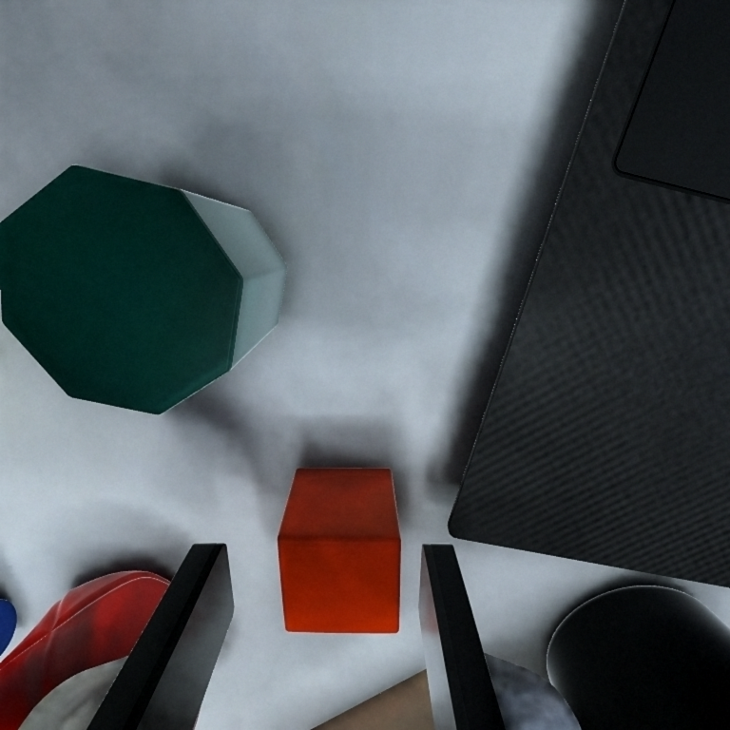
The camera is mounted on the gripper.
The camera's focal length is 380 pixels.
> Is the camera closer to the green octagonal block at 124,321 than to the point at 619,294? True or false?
True
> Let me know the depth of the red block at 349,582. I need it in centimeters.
9.1 cm
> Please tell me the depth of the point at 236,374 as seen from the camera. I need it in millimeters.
107 mm
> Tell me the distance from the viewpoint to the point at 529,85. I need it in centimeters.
8.7 cm
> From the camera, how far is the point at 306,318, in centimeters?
10.2 cm
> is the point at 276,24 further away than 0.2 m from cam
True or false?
False
